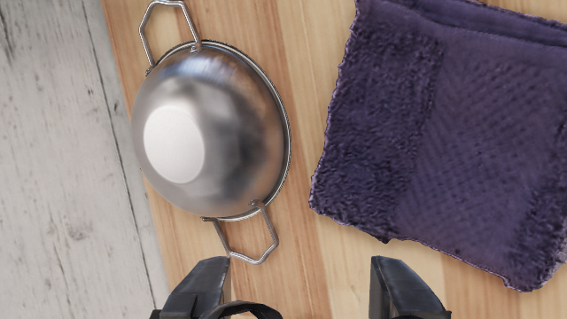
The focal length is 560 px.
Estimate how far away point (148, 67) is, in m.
0.31
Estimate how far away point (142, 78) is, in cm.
31.4
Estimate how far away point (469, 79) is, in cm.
21.6
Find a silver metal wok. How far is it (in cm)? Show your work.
Position in the image: (212, 144)
Edge pixels: (156, 191), (262, 69)
Size in the image = √((262 - 156)² + (191 - 69)²) = 162 px
Physical size ≈ 8.3 cm
Distance = focal length · physical size / size in the image = 560 · 8.3 / 162 = 28.7 cm
